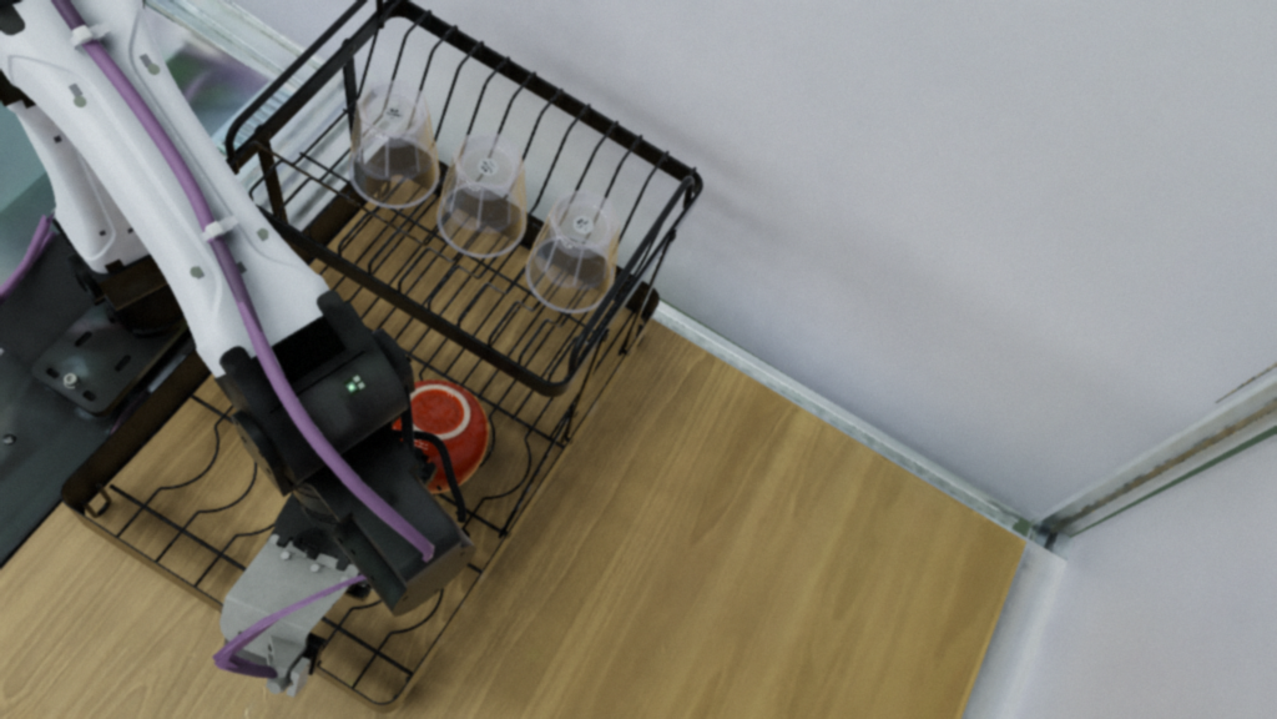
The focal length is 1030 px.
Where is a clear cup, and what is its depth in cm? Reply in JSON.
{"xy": [494, 164], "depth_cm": 68.3}
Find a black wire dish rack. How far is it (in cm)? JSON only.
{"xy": [639, 291], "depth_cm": 91.0}
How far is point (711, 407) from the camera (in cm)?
93.5
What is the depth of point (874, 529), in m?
0.914
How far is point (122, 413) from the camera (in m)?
0.831
